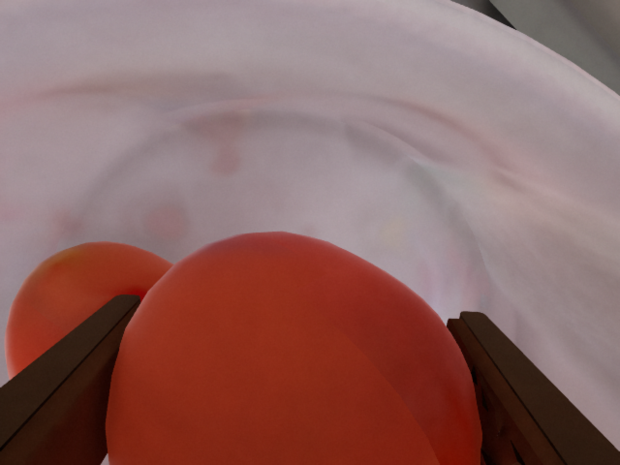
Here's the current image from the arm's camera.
Prompt: Estimate the distance from the camera to the spot at (190, 198).
1) 12.2 cm 2) 6.0 cm
Response: 1

Prompt: Estimate the distance from the camera to the spot at (205, 88).
1) 11.9 cm 2) 5.7 cm 3) 8.2 cm 4) 17.2 cm
Response: 3

Prompt: Estimate the distance from the camera to the spot at (531, 256).
1) 9.2 cm 2) 15.4 cm
Response: 1

